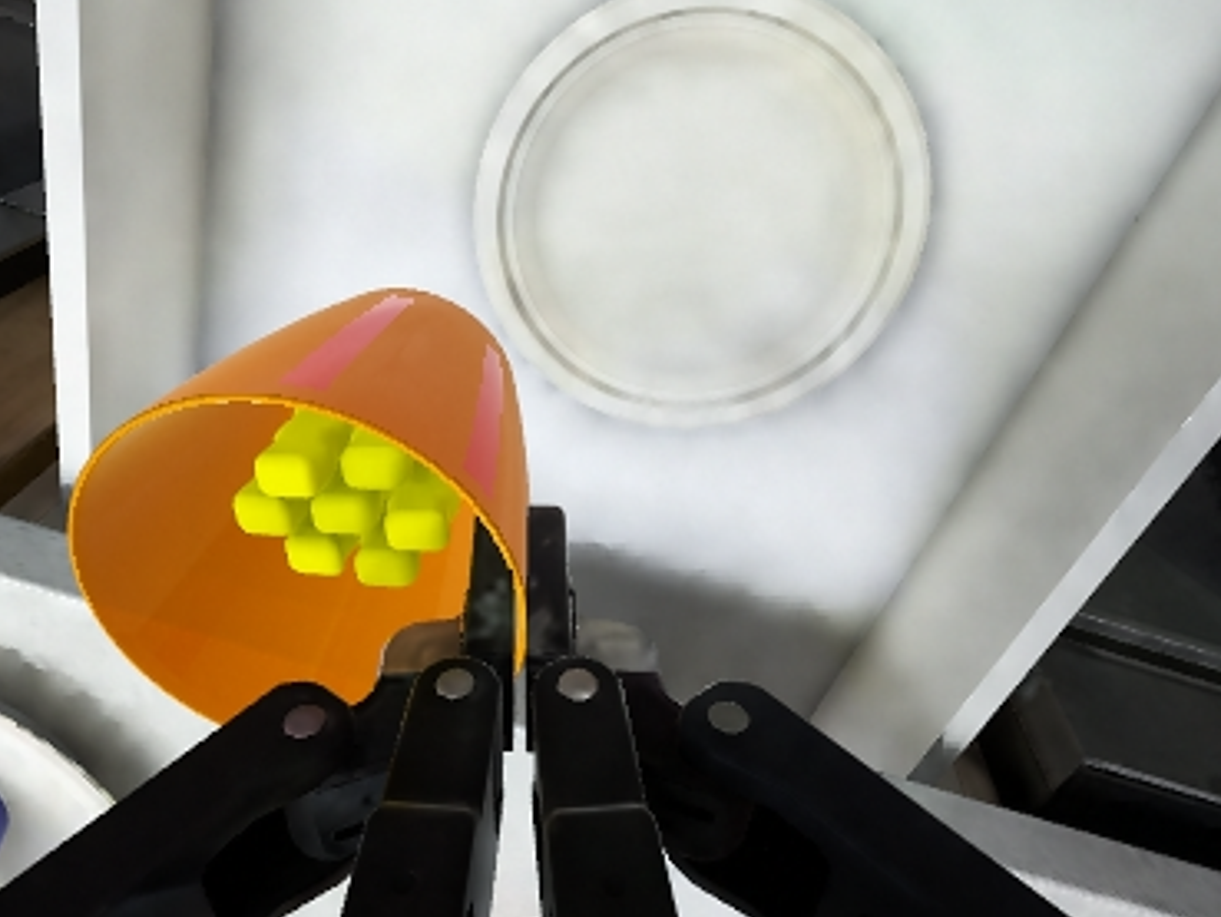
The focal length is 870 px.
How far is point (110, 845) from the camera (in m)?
0.094
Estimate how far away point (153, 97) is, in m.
0.316
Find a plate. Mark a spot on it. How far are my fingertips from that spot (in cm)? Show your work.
Where the fingertips would meet: pixel (521, 549), depth ≈ 15.7 cm
Plate: pixel (709, 279), depth ≈ 37.1 cm
Forward = object depth - fingertip depth = 37.1 - 15.7 = 21.4 cm
Right of the fingertips ≈ 7.7 cm
Down from the fingertips ≈ -9.7 cm
Total distance = sqrt(forward^2 + right^2 + down^2) = sqrt(21.4^2 + 7.7^2 + (-9.7)^2) = 24.7 cm
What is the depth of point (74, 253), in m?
0.301
